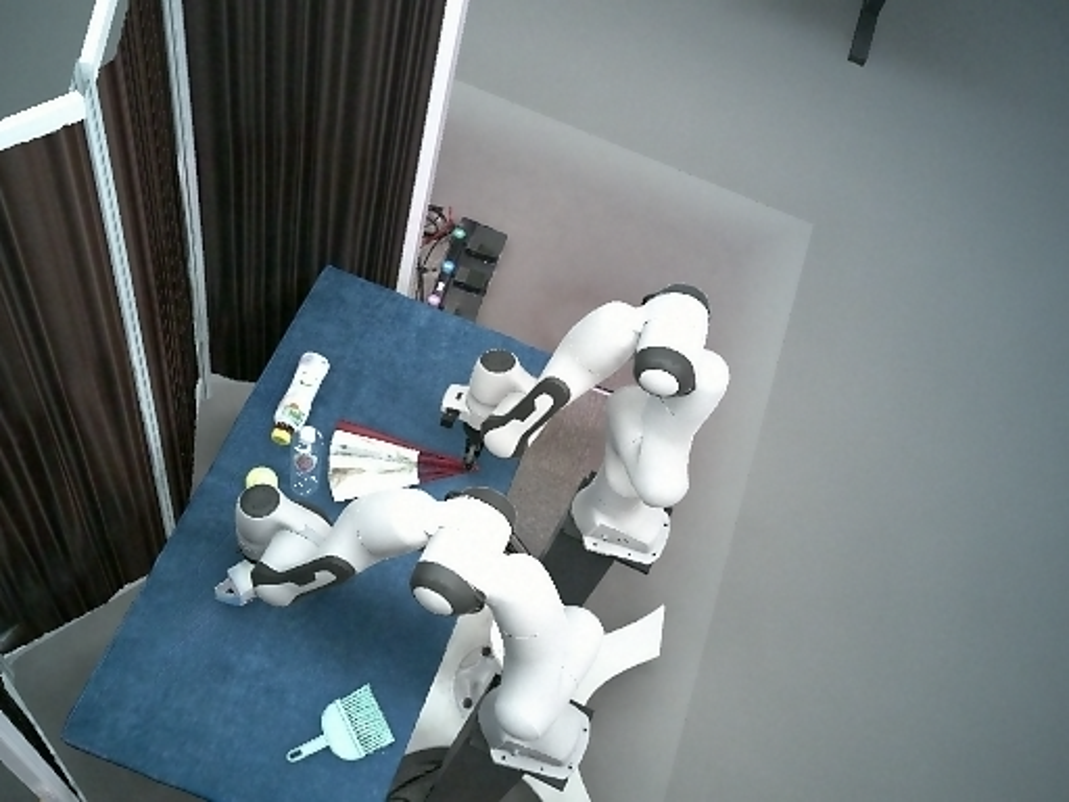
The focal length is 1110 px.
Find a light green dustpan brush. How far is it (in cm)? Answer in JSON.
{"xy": [335, 725], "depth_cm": 213.3}
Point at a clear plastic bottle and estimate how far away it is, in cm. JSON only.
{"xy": [310, 462], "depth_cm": 221.6}
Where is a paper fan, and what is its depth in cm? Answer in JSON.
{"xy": [397, 460], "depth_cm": 242.3}
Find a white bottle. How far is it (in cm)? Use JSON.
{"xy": [301, 402], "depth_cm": 239.6}
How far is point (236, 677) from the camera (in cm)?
214.4
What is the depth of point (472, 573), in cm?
168.0
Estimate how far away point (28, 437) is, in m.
1.960
